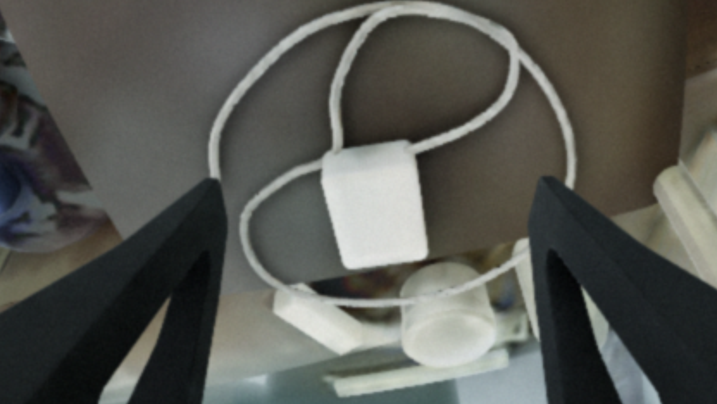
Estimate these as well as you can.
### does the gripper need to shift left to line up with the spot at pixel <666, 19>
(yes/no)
no

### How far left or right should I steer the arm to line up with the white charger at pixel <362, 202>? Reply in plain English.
Roughly 6 millimetres to the left for the white charger.

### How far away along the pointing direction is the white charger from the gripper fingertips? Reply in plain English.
It's 128 millimetres.

